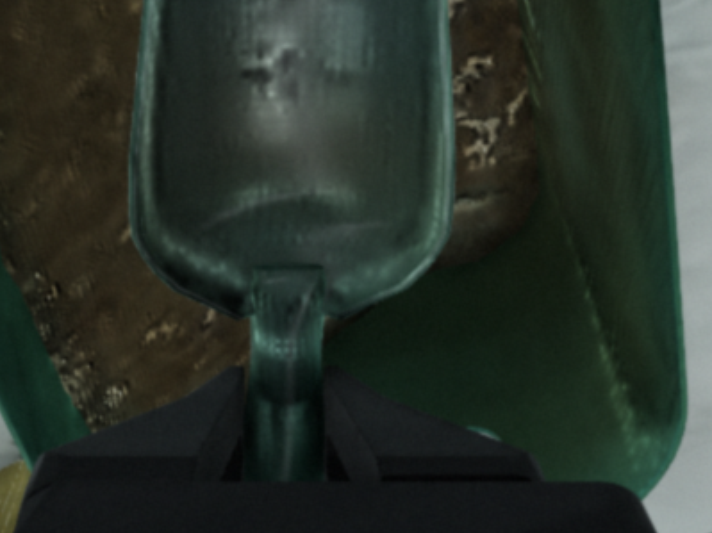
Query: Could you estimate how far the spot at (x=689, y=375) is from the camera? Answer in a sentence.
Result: Its depth is about 46.8 cm.
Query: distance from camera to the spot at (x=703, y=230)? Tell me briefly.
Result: 43.1 cm from the camera.
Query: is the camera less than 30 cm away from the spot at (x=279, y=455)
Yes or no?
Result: yes
